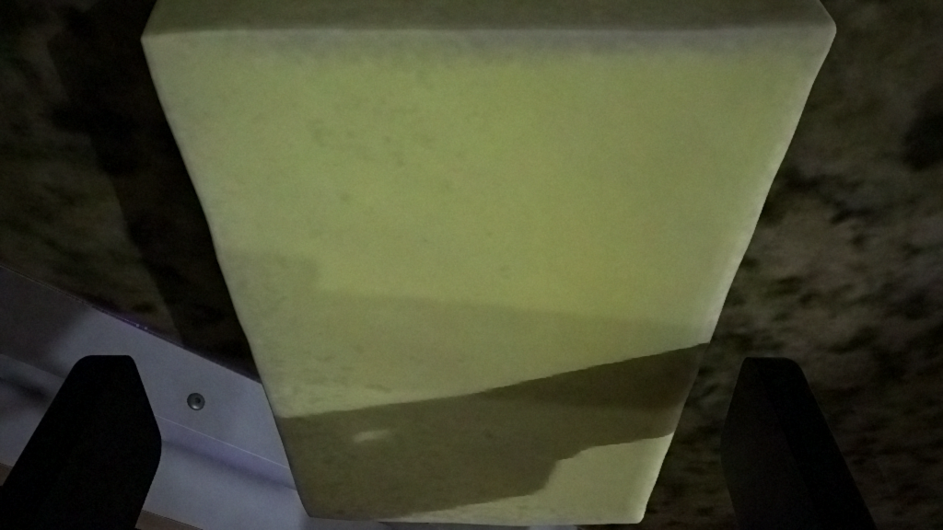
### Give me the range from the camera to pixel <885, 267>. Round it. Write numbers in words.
five inches

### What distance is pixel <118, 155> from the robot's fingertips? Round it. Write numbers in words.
two inches

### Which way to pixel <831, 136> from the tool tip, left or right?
right

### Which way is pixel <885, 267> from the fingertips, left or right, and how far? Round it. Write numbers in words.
three inches right

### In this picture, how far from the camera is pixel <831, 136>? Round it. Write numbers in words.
four inches

